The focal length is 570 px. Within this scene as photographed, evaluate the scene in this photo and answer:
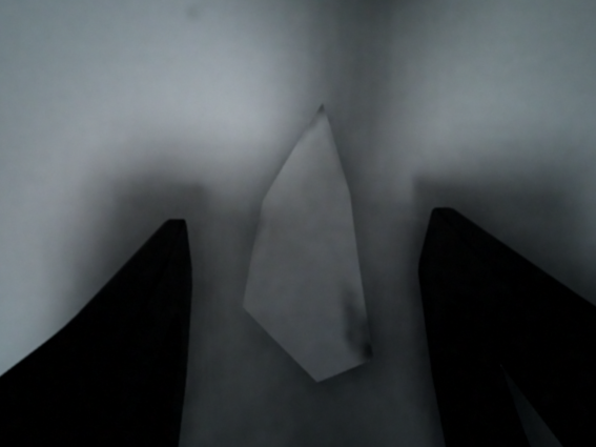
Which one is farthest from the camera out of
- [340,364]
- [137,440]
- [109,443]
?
[340,364]

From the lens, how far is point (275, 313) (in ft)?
0.332

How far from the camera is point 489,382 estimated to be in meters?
0.079

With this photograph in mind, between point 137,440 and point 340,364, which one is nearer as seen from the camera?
point 137,440

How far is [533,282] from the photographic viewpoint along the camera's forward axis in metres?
0.063

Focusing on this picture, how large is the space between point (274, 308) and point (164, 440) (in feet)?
0.104

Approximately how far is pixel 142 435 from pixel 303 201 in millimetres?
47

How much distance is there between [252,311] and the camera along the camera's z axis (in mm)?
102

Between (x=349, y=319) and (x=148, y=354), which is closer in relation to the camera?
(x=148, y=354)

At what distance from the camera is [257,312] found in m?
0.102

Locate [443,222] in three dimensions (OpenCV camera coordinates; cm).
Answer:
(2.1, 0.0, 8.3)

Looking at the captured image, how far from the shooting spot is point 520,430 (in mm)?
77

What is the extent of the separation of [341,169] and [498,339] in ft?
0.152

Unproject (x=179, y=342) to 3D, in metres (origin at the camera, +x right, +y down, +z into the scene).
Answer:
(-0.017, 0.017, 0.083)

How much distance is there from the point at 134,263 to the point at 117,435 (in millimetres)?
24

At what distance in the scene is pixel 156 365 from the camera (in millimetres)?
81

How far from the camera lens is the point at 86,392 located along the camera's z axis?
4.7 centimetres
